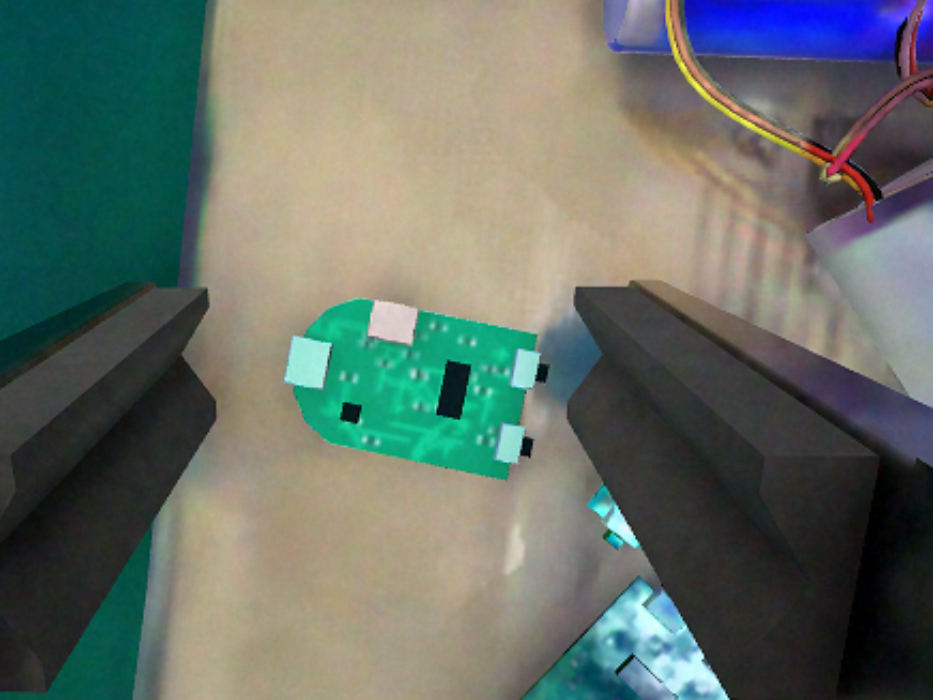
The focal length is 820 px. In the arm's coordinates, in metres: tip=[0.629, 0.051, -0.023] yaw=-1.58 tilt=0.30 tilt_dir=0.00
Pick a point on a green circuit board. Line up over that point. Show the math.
Green circuit board: at (356, 356)
Spot straight below the gripper: (391, 350)
Offset right in the picture ≈ -0.006 m
Offset up in the picture ≈ -0.001 m
Picture right, in the arm's axes = (cos(yaw), sin(yaw)) = (cos(-1.58), sin(-1.58)) = (-0.009, -1.000)
Picture up, in the arm's axes = (-sin(yaw), cos(yaw)) = (1.000, -0.009)
Move = offset right × picture right + offset up × picture up = -0.006 × (-0.009, -1.000) + (-0.001) × (1.000, -0.009) = (-0.001, 0.006) m
Target = tip + move = (0.629, 0.051) + (-0.001, 0.006) = (0.628, 0.057) m
Distance to move = √((-0.001)² + 0.006²) = 0.006 m
Lined up already (within 0.02 m)? 0.006 < 0.02, so yes
